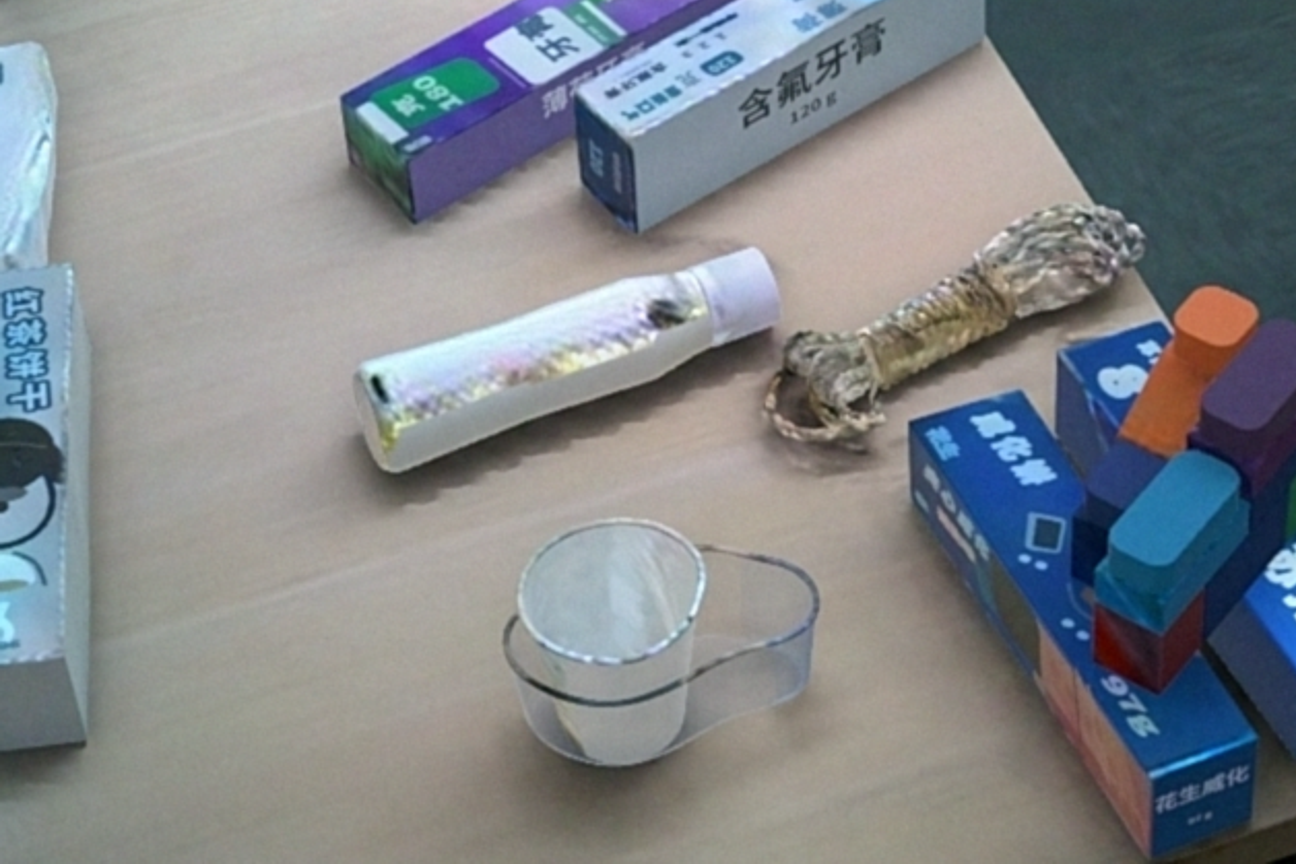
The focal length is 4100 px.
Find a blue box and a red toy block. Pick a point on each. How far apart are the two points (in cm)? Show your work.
Blue box: pixel (991, 495), depth ≈ 168.0 cm
Red toy block: pixel (1150, 654), depth ≈ 159.0 cm
Gap in the image plane ≈ 8.1 cm
Depth gap = 168.0 − 159.0 = 9.0 cm
Straight-line distance = √(gap in the image plane² + depth gap²) = √(8.1² + 9.0²) = 12.1 cm
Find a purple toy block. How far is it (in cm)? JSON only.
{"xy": [1239, 411], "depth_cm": 158.4}
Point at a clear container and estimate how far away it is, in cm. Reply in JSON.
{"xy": [754, 605], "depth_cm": 168.5}
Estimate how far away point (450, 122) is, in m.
1.86
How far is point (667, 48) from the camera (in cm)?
186.5
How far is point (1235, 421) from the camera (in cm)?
158.0
